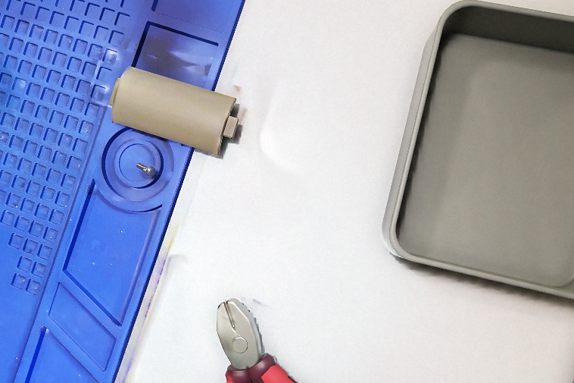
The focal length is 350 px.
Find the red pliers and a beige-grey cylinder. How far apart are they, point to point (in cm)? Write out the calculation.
Red pliers: at (248, 356), depth ≈ 17.2 cm
Beige-grey cylinder: at (150, 106), depth ≈ 17.6 cm
Difference in the image plane ≈ 13.2 cm
Depth difference = 17.6 − 17.2 = 0.4 cm
Total distance = √(difference in the image plane² + depth difference²) = √(13.2² + 0.4²) = 13.2 cm
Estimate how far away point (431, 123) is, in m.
0.171
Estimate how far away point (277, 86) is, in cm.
18.1
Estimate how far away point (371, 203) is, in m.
0.177
